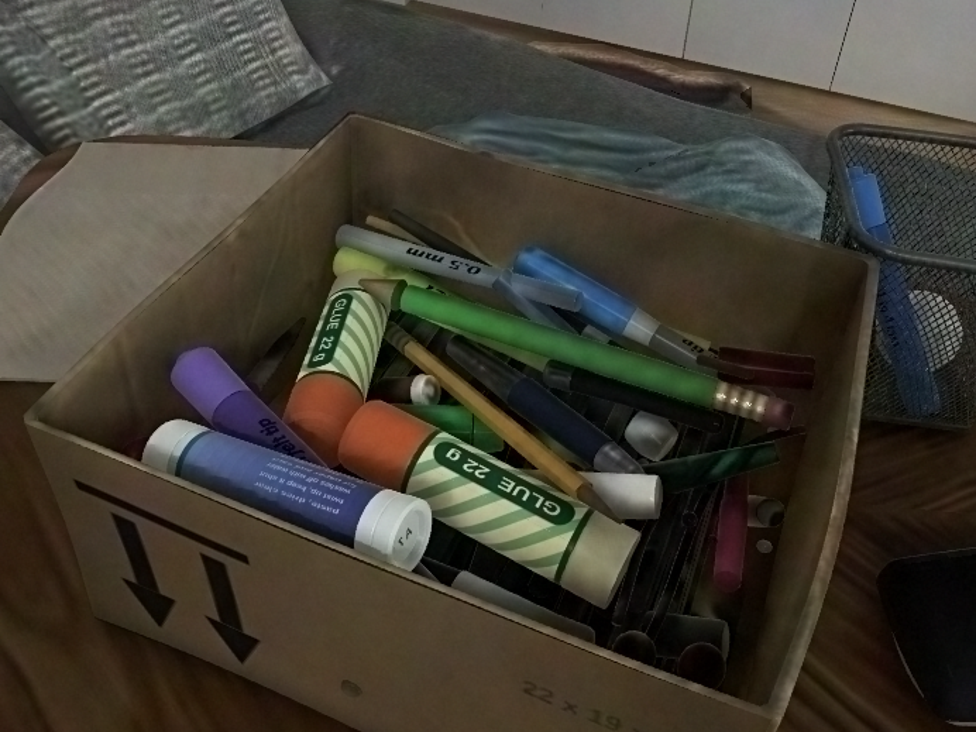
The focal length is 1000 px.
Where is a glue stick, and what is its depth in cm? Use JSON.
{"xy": [334, 349], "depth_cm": 37.3}
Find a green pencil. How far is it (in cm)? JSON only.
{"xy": [602, 357], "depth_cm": 37.4}
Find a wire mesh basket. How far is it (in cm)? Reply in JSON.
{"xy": [952, 411], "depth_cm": 44.7}
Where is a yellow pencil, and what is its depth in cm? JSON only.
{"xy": [573, 478], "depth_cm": 31.2}
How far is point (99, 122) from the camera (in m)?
1.18
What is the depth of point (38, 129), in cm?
115.8
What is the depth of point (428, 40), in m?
1.63
